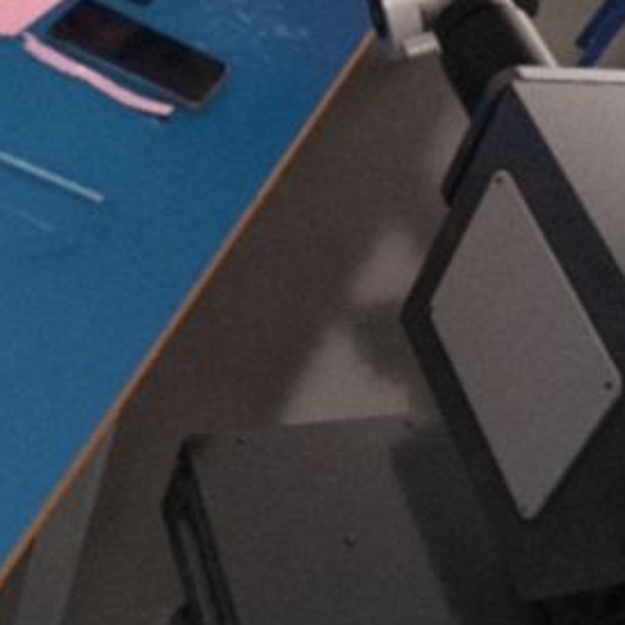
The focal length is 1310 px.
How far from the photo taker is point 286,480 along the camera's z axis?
143.0 centimetres

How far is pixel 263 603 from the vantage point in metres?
1.32

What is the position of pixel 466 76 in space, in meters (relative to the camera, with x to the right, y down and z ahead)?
(0.136, -0.209, 1.147)

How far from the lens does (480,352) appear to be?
1060 millimetres

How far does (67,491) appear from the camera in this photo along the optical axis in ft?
4.35

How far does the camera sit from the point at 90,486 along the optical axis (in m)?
1.32

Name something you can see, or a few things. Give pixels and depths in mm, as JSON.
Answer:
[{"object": "smartphone", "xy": [80, 28], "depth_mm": 1255}]

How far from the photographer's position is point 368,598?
135.7 centimetres

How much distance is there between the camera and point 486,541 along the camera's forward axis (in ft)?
4.75

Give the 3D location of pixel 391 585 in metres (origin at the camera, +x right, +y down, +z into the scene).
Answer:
(0.083, 0.286, 1.376)

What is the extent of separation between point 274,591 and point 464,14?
1.968 ft

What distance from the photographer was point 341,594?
1.35 meters
